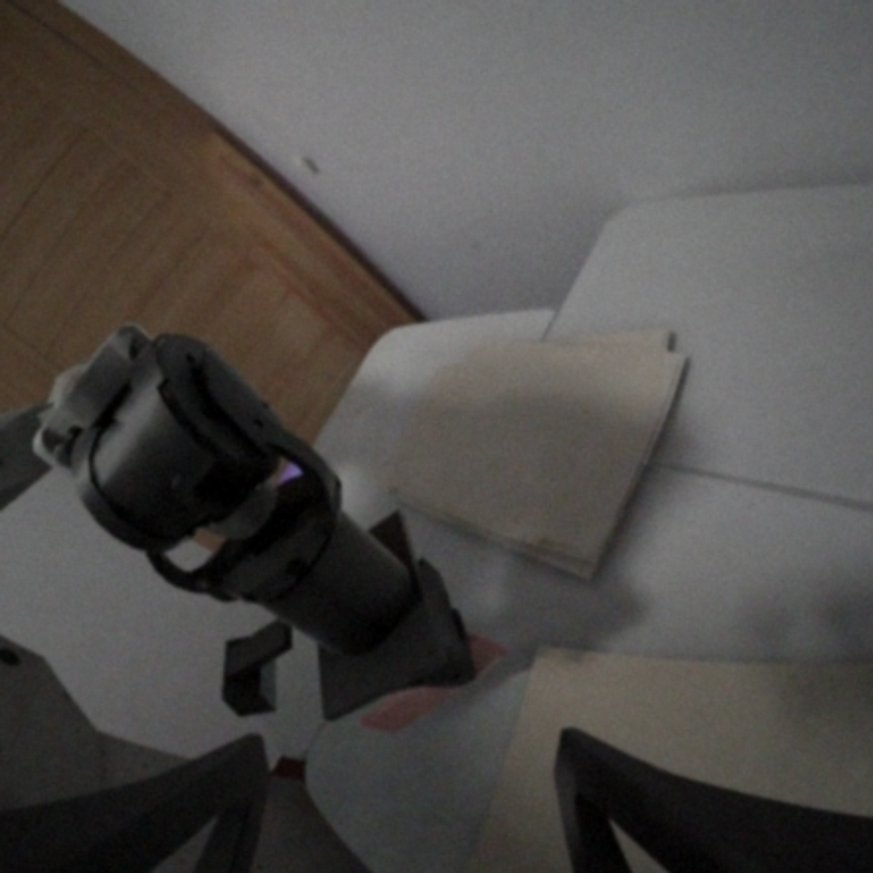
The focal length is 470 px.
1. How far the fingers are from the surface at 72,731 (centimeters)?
Right now, the surface at 72,731 is 39.2 cm from the gripper tips.
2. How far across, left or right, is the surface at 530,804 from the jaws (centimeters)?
To be in line with the surface at 530,804, the fingertips should slide 7.2 cm right.
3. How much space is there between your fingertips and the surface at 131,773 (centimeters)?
The surface at 131,773 lies roughly 41.5 cm from the fingertips.
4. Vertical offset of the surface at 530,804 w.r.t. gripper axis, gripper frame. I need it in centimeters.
On the wrist cam picture, the surface at 530,804 is away from where the fingers aim, vertically, by 16.6 cm down.
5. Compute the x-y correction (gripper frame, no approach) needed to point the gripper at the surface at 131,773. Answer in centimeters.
The in-plane displacement from the gripper axis to the surface at 131,773 amounts to 26.9 cm left and 24.4 cm down.
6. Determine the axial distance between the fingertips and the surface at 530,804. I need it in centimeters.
Projected onto the approach axis, the distance from the fingertips to the surface at 530,804 comes to 13.4 cm.
